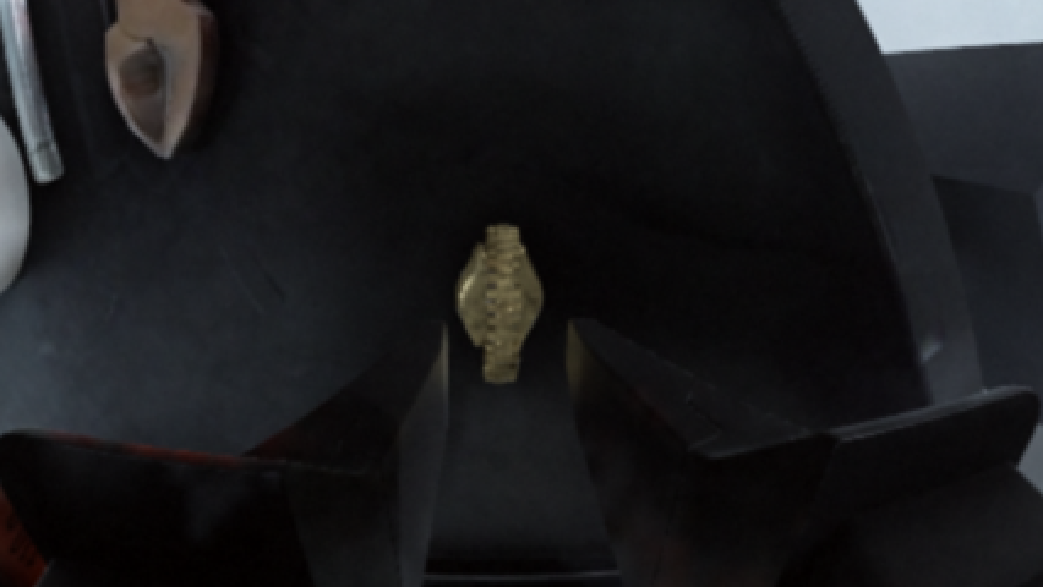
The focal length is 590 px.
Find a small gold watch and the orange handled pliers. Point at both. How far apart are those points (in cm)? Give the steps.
Small gold watch: at (493, 292), depth ≈ 11.5 cm
Orange handled pliers: at (167, 11), depth ≈ 11.3 cm
Offset in the image plane ≈ 9.6 cm
Depth offset = 11.5 − 11.3 = 0.2 cm
Total distance = √(offset in the image plane² + depth offset²) = √(9.6² + 0.2²) = 9.6 cm
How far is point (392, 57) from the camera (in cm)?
13.0
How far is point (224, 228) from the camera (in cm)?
13.5
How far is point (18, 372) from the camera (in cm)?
14.0
